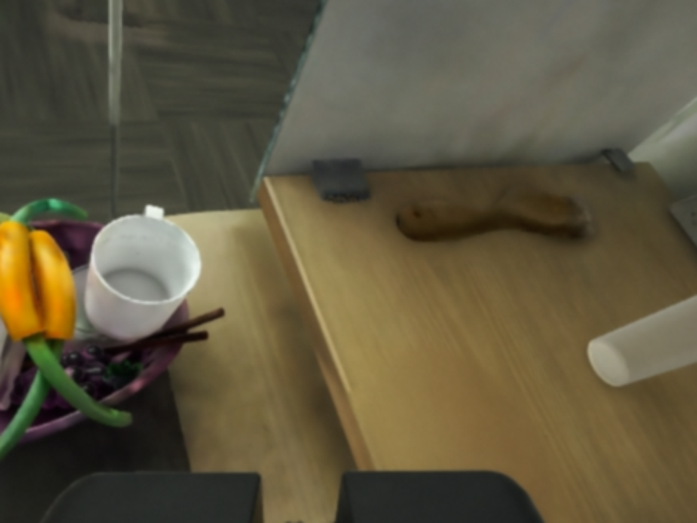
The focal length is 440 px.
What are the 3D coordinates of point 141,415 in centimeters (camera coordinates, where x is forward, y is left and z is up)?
(38.8, 18.5, -13.8)

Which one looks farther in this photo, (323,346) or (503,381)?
(503,381)

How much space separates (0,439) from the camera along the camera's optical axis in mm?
244

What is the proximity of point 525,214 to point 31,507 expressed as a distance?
560mm

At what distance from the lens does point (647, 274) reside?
60.8cm

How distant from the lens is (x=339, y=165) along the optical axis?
441mm

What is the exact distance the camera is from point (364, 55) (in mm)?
344

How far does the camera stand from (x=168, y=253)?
34.1cm

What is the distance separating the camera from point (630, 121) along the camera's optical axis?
0.69 meters

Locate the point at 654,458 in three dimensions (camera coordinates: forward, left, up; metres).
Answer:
(0.438, -0.294, -0.189)

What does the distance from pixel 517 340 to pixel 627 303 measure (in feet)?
0.69

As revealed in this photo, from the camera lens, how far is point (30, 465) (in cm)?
33.7

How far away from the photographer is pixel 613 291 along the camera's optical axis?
552mm

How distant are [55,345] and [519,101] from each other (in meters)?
0.49

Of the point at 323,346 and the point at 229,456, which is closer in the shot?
the point at 323,346

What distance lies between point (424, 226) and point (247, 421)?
0.26 meters

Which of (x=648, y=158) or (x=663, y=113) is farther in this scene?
(x=648, y=158)

